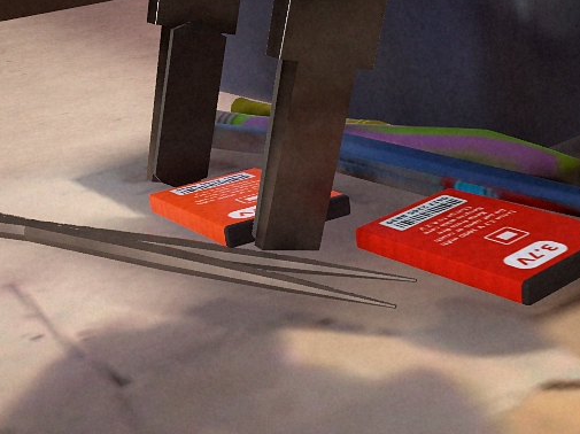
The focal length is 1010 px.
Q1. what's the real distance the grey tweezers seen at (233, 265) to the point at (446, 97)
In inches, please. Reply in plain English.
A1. Going straight from the grey tweezers seen at (233, 265) to the point at (446, 97) covers 3.8 inches.

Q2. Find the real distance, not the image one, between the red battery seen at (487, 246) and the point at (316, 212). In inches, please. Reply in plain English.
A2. Measured point to point, the red battery seen at (487, 246) and the point at (316, 212) are 1.6 inches apart.

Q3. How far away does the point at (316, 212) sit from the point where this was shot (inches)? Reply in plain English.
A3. The camera is separated from the point at (316, 212) by 9.2 inches.

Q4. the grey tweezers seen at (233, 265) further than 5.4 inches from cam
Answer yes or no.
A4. yes

